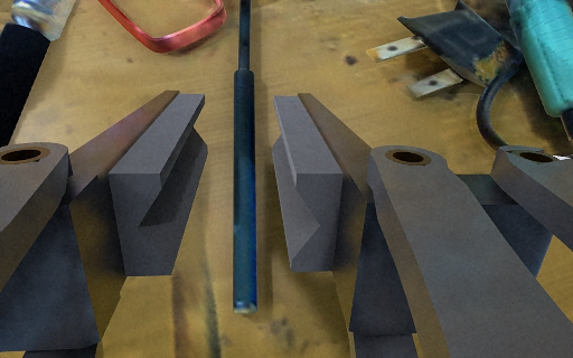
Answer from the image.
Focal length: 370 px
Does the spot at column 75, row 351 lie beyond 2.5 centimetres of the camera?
Yes.
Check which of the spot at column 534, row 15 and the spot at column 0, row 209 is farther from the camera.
The spot at column 534, row 15.
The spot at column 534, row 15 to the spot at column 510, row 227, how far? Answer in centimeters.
13.6 centimetres.
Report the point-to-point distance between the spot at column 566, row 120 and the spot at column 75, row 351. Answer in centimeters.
17.0 centimetres.
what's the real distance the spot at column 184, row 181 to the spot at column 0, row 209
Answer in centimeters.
5.3 centimetres.
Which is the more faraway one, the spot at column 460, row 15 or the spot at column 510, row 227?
The spot at column 460, row 15.
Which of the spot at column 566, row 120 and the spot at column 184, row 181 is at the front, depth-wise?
The spot at column 184, row 181.
